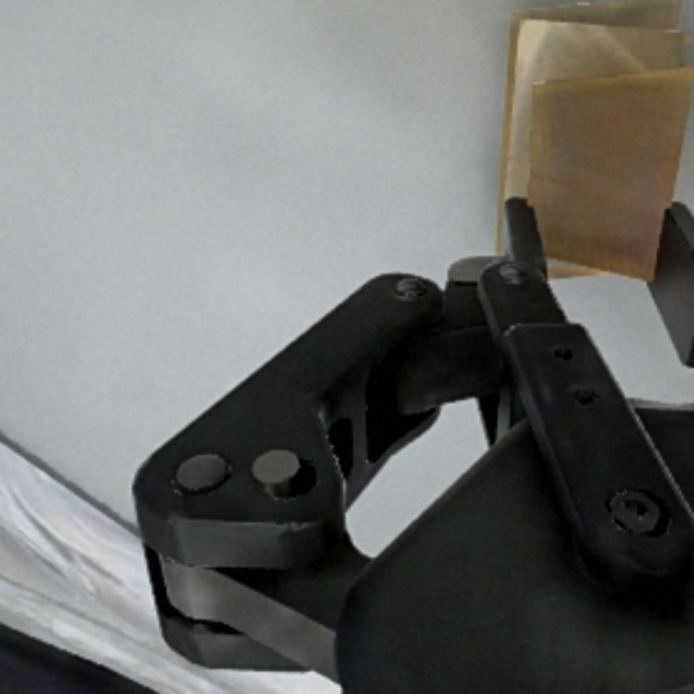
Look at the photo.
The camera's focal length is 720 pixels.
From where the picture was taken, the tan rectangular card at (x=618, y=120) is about 13.8 centimetres away.
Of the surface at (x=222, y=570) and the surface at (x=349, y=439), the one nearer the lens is the surface at (x=222, y=570).
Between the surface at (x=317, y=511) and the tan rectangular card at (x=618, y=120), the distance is 10.4 centimetres.
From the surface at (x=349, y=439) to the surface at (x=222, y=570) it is 2.9 centimetres.
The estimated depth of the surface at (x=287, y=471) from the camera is 8.5 centimetres.
